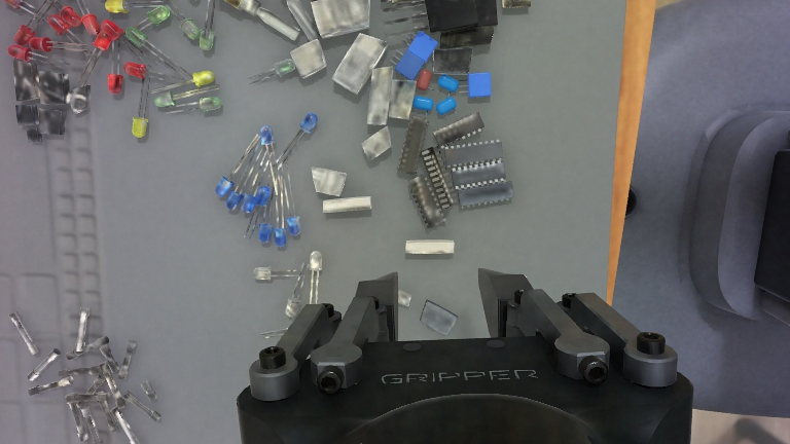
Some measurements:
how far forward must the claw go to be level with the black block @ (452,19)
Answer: ~3.7 centimetres
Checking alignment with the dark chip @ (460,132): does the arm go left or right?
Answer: right
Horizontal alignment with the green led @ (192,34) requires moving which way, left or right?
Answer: left
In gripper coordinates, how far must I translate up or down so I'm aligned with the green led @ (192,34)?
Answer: 9.6 centimetres up
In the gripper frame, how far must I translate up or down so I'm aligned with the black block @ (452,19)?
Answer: 10.2 centimetres up
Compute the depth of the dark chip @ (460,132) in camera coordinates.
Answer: ~26.5 centimetres
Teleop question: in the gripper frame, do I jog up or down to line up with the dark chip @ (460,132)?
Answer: up
